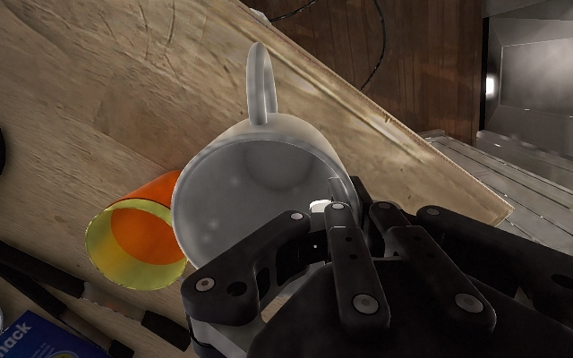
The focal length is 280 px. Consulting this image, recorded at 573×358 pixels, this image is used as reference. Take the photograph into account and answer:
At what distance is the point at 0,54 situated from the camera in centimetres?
26.0

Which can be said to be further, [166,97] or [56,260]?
[56,260]

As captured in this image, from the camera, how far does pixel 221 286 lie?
0.08m

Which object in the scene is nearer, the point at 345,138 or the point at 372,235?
the point at 372,235

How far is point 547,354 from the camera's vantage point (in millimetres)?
63

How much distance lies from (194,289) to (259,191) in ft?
0.52

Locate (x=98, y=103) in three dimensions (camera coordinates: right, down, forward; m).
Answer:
(-0.183, -0.073, 0.275)

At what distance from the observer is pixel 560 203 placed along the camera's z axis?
59.1cm

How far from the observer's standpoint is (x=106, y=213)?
222 mm

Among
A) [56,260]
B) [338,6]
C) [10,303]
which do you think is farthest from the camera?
[338,6]

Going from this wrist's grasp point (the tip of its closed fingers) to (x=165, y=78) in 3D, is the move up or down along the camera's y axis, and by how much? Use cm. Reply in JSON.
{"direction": "up", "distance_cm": 10.2}

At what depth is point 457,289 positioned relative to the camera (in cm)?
7.3

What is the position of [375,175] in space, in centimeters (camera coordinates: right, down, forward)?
(9.4, -0.3, 30.0)

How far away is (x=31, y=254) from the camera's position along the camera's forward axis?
34.2 centimetres

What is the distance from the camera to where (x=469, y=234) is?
4.09 inches

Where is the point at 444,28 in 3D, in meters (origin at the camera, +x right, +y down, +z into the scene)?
(0.595, -0.568, 1.067)

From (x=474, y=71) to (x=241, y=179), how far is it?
4.124 ft

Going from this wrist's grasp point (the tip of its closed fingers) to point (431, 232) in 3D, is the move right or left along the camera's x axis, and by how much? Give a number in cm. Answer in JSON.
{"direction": "right", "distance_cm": 2.5}

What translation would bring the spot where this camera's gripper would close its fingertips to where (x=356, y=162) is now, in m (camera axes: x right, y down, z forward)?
(0.040, -0.025, 0.125)

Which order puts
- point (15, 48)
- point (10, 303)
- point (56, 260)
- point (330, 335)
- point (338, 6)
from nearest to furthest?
1. point (330, 335)
2. point (15, 48)
3. point (56, 260)
4. point (10, 303)
5. point (338, 6)

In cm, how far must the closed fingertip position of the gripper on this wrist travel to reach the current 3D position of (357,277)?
9.5

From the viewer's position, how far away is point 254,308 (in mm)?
81

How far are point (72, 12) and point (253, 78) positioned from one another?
22.8cm

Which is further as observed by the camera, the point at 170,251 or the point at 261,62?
the point at 170,251

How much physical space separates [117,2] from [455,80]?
123.2 centimetres

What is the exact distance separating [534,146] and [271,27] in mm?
1083

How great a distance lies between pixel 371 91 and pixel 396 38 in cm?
20.7
